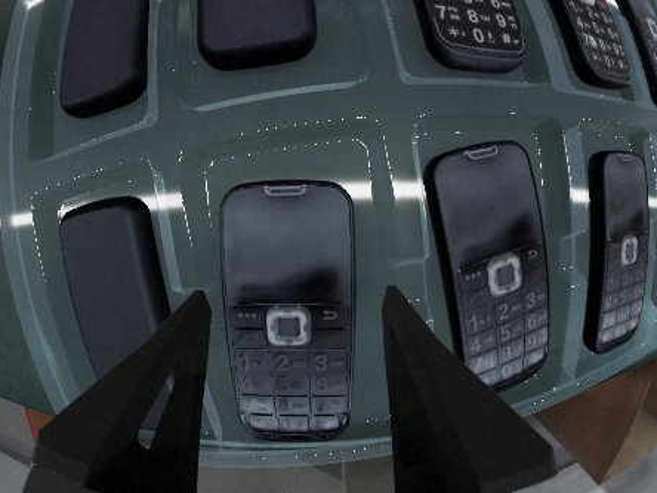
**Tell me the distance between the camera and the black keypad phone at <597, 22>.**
10.8cm.

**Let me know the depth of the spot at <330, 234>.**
11.9cm.

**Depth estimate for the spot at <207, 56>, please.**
10.8cm.

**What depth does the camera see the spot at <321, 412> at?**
12.8cm.

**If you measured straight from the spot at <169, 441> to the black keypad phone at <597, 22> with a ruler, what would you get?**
29.5cm.

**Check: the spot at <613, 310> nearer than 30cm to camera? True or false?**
True.

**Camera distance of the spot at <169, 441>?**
8.5cm.

